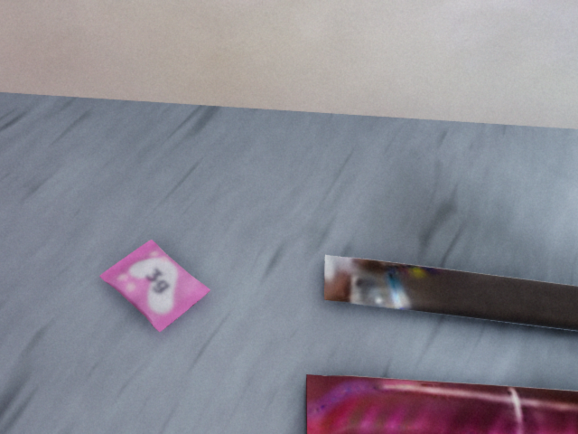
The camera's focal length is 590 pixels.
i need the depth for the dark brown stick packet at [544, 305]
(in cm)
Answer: 24.0 centimeters
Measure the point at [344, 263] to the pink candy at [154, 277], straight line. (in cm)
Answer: 7.6 centimeters
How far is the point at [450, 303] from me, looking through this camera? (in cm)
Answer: 23.6 centimeters
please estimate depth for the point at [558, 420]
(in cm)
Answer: 20.6 centimeters
